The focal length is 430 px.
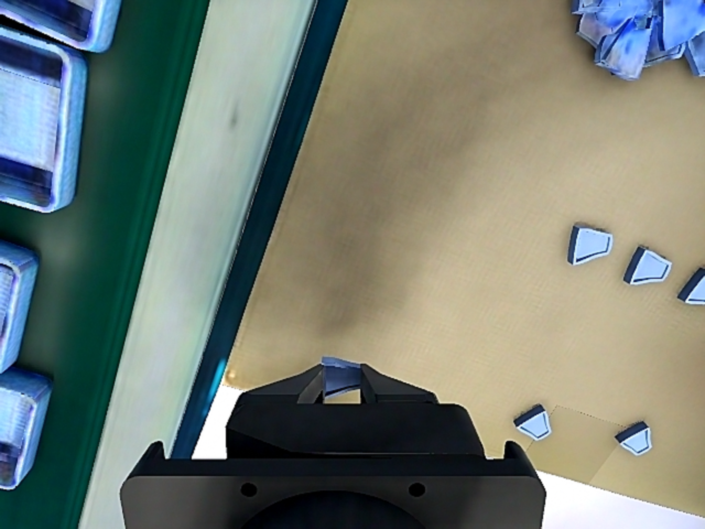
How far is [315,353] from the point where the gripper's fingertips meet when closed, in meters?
0.040

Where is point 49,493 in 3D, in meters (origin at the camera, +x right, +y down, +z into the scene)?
(-0.196, 0.148, 0.279)

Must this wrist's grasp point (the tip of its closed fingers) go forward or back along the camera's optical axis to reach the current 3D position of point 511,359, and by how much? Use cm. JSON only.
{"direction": "forward", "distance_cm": 4.4}

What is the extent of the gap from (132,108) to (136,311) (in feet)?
0.331

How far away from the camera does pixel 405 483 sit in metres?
0.102

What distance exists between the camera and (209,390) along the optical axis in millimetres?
254

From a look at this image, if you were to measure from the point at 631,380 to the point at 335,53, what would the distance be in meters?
0.252

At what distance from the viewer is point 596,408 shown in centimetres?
26.9

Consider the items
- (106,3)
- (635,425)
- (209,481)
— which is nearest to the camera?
(209,481)

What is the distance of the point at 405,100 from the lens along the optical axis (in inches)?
7.85

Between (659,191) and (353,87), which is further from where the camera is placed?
(659,191)

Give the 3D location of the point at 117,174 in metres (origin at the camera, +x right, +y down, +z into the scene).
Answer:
(-0.115, -0.044, 0.211)

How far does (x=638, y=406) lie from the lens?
27.0 cm

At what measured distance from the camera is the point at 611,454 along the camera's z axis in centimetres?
28.3

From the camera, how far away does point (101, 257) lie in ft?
0.739

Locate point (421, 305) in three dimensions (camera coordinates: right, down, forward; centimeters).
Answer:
(3.8, 2.3, 23.7)

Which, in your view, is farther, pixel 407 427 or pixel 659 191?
pixel 659 191

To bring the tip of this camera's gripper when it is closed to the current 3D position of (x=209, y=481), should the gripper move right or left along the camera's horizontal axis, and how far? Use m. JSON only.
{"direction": "left", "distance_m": 0.029}

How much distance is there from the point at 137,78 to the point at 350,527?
0.200m

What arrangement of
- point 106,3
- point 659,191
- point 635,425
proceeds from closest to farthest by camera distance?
point 106,3, point 659,191, point 635,425

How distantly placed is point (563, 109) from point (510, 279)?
8.8cm

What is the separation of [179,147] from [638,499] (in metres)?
0.366

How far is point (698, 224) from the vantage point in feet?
0.750

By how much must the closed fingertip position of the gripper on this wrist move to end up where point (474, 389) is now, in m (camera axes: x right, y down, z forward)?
(0.078, 0.021, 0.051)

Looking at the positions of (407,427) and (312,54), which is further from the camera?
(312,54)

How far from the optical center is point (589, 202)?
0.726 ft

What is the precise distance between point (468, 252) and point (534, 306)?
0.171 ft
